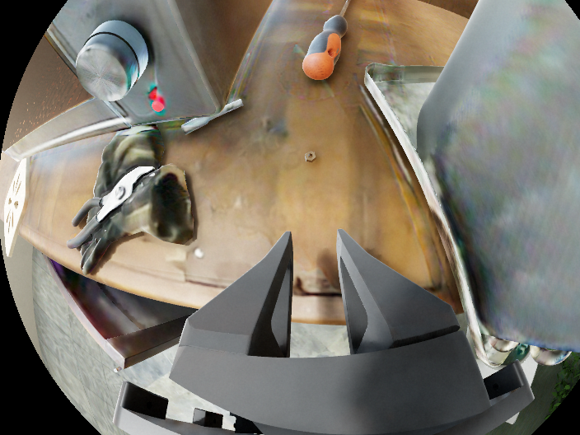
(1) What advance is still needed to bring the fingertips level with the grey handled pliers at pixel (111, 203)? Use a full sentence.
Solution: Depth-wise, along the approach, the grey handled pliers at pixel (111, 203) lies in front of the fingers by 2.9 centimeters.
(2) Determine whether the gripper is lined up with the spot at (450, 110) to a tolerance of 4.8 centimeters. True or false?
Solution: False
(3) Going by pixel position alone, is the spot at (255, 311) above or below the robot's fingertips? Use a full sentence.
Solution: In the photo, the spot at (255, 311) is below the robot's fingertips.
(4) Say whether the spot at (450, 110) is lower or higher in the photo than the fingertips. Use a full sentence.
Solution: In the photo, the spot at (450, 110) appears higher than the fingertips.
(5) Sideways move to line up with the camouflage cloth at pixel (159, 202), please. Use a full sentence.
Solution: Relative to the jaws, the side-to-side position of the camouflage cloth at pixel (159, 202) is 10.8 centimeters to the left.
